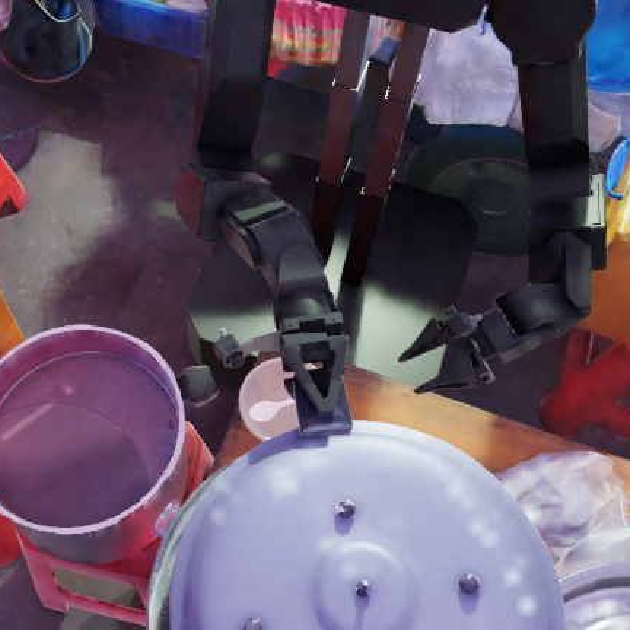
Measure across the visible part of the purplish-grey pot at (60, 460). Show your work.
Actual span ≈ 35.3 cm
Edge pixels: (24, 536), (132, 337)
Apparent span = sqrt((132 - 24)^2 + (536 - 337)^2) = 226 px
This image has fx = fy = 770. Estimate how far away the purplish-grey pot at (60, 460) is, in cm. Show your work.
Distance from the camera = focal length * actual span / apparent span = 770 * 35.3 / 226 = 120.3 cm
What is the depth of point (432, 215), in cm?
194.9
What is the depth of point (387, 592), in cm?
67.2
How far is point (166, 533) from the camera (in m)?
0.78
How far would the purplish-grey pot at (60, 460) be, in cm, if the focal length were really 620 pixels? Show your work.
Distance from the camera = focal length * actual span / apparent span = 620 * 35.3 / 226 = 96.8 cm
